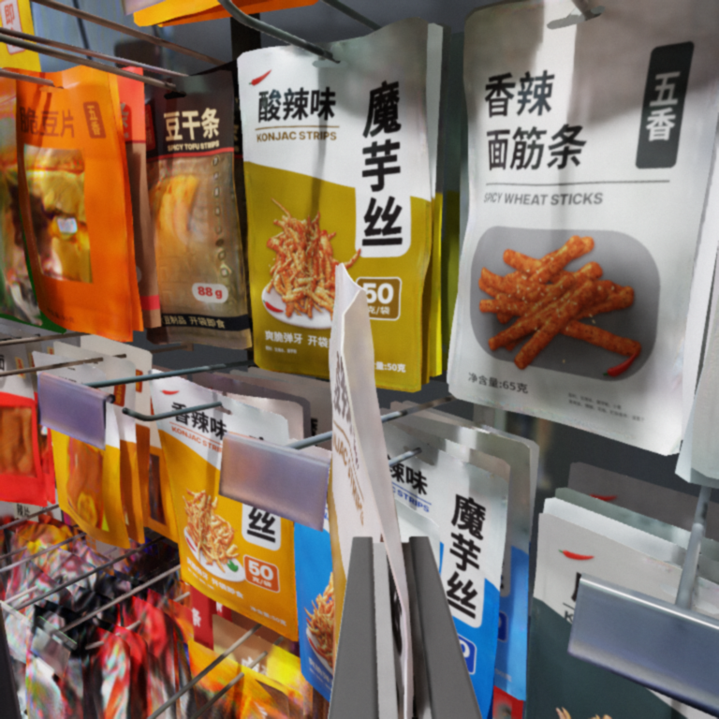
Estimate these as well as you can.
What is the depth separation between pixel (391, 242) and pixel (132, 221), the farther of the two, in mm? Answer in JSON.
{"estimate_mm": 127}
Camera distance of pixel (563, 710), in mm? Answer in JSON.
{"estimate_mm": 414}
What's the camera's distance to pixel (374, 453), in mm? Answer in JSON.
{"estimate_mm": 88}
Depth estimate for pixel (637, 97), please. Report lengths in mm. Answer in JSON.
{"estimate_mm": 302}
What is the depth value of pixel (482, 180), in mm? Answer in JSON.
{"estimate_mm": 383}
